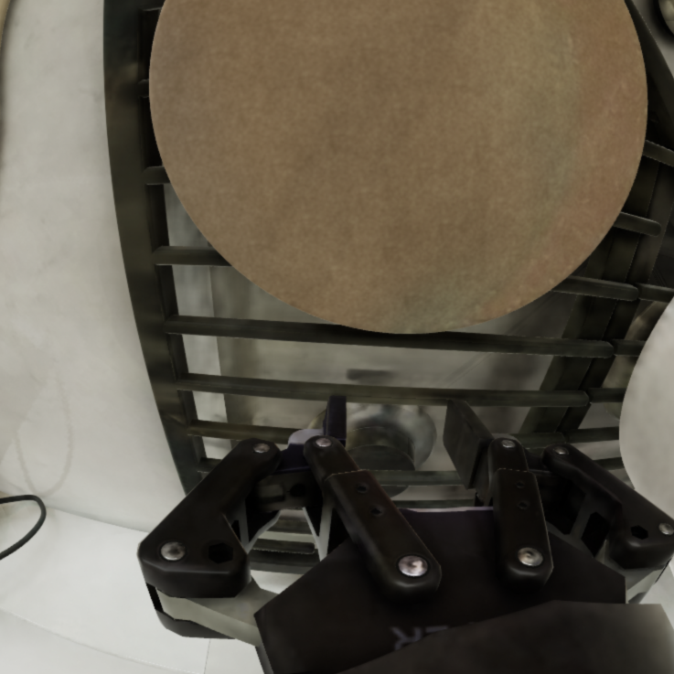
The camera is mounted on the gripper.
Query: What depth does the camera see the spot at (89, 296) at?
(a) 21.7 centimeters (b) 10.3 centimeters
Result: a
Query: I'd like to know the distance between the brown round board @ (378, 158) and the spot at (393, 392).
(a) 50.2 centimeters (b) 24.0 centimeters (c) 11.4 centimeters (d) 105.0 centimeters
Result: c
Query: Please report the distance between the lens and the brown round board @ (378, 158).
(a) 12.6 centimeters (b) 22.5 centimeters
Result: a
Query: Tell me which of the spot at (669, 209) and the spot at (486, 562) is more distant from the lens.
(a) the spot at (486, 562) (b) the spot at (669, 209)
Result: b
